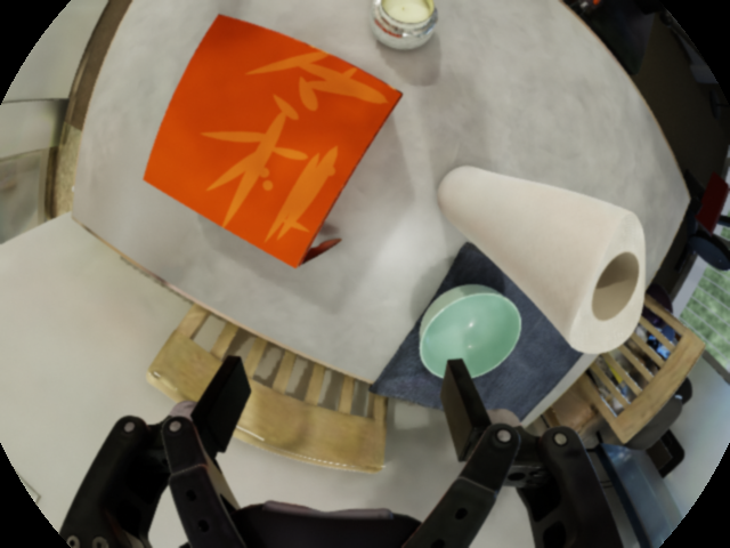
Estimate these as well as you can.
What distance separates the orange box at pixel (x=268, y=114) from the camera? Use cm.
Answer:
21.2
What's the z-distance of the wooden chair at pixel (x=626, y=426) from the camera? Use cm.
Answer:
50.3
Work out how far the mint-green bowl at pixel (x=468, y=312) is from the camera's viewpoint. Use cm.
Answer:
41.1
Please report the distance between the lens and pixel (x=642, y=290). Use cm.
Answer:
10.0
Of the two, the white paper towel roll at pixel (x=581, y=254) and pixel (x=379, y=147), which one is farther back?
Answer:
pixel (x=379, y=147)
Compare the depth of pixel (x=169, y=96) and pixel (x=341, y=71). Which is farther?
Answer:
pixel (x=169, y=96)
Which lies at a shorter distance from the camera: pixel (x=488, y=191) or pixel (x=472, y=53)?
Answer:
pixel (x=488, y=191)
